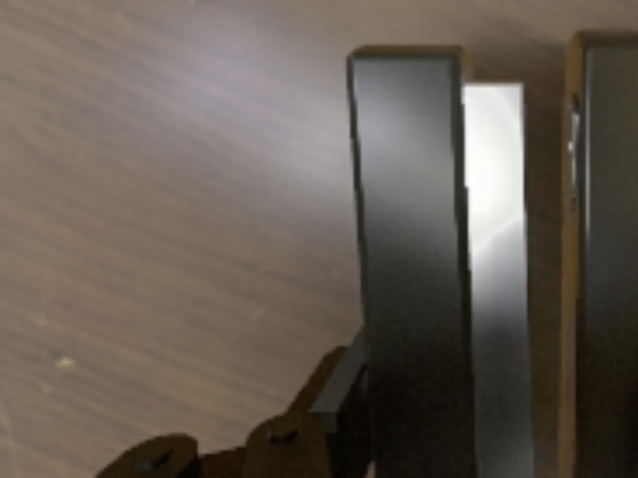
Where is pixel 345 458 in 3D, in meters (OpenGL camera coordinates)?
(0.008, -0.038, -0.109)

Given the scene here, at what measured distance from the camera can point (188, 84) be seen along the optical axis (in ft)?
0.603

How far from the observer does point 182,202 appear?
0.197 metres

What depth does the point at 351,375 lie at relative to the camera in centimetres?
11.8

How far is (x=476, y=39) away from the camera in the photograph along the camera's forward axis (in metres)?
0.149

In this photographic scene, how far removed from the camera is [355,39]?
16.2cm

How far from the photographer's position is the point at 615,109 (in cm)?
8.1

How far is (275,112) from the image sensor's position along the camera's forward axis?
0.581ft

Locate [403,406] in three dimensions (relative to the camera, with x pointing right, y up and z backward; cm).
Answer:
(2.0, -3.3, -11.6)

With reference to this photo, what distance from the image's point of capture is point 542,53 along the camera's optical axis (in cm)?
14.3

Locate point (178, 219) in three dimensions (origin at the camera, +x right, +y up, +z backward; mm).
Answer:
(-39, 10, -199)

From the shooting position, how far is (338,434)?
0.356 ft
